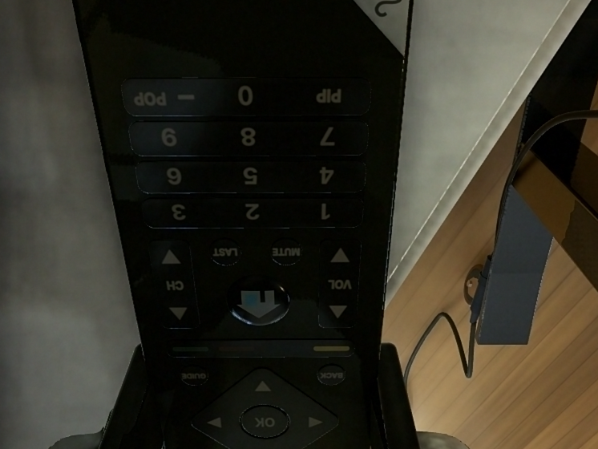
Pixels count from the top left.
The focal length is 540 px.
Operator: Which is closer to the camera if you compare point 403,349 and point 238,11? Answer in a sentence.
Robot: That would be point 238,11.
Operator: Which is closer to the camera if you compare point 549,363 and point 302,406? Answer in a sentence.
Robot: That would be point 302,406.
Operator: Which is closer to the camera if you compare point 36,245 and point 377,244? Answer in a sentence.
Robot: That would be point 377,244.
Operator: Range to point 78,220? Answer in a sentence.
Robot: I'd say 14.8 cm.
